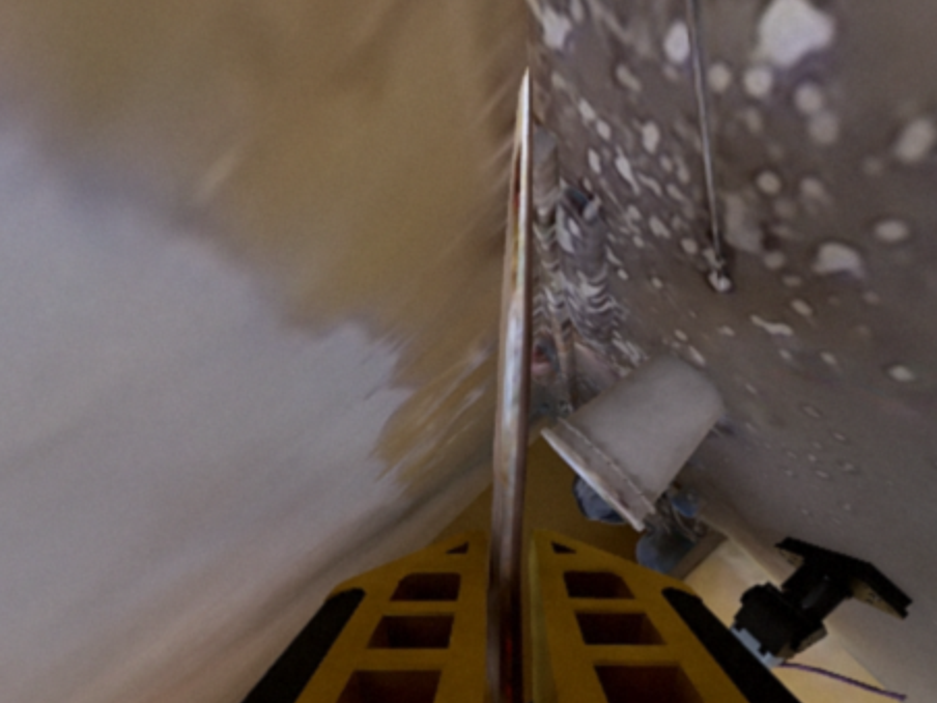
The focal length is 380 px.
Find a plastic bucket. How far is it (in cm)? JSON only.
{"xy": [627, 430], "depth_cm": 46.0}
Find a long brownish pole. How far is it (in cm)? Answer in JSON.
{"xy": [544, 156], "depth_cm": 35.2}
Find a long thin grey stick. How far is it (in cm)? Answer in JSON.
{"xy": [693, 50], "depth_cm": 20.4}
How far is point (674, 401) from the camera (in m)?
0.465
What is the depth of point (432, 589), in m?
0.072
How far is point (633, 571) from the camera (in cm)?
7.0
